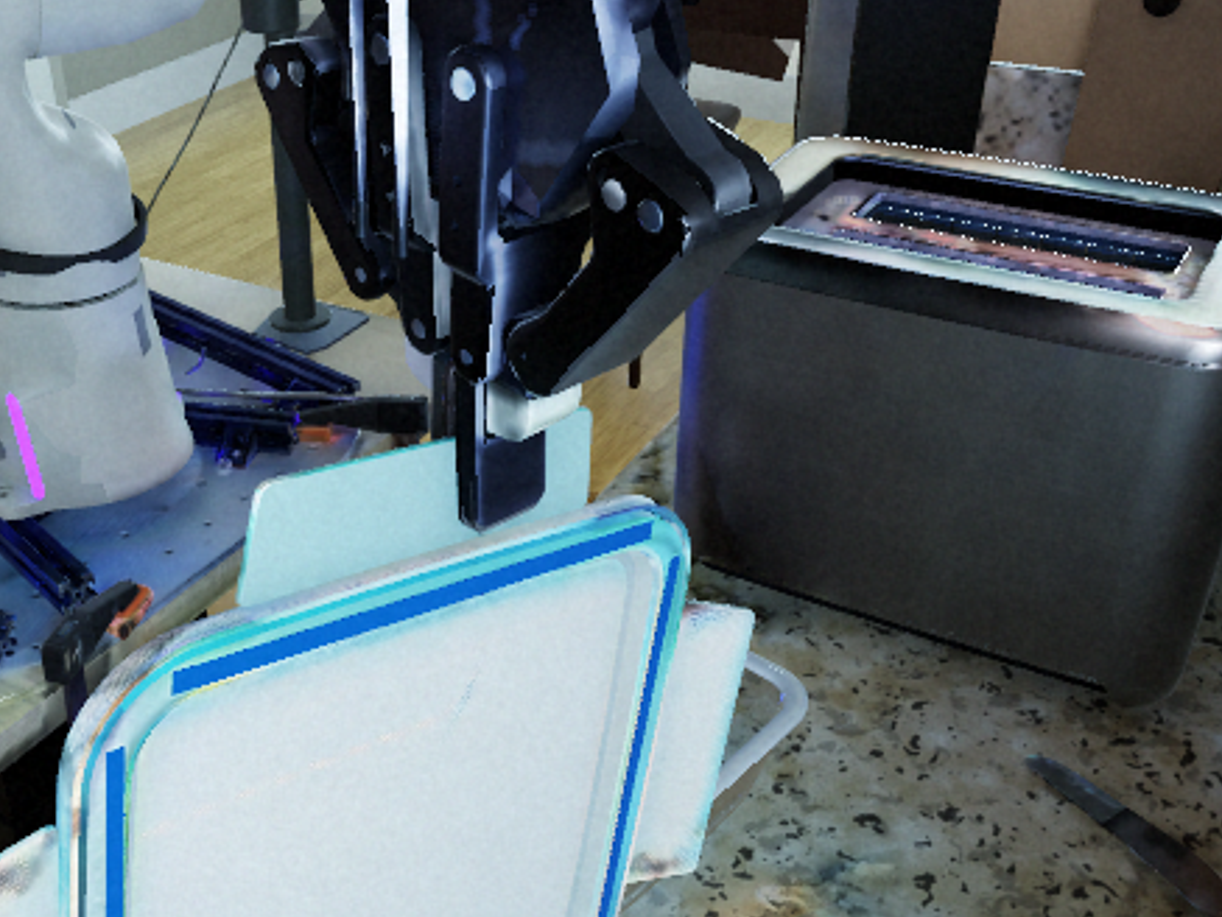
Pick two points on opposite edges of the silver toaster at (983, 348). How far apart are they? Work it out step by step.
Real size: about 25.1 cm
Edges: (894, 628), (1042, 165)
Size in the image = sqrt((1042 - 894)^2 + (628 - 165)^2) = 486 px
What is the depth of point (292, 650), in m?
0.297
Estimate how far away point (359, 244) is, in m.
0.307
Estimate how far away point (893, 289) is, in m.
0.655
